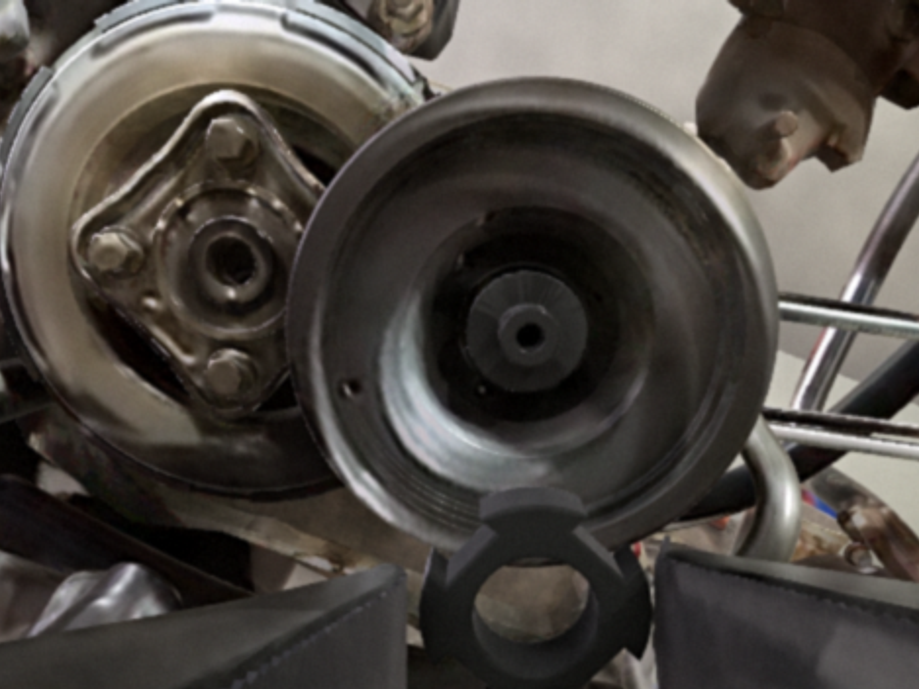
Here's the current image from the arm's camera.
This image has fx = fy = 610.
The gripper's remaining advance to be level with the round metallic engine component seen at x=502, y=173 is 2.7 inches.
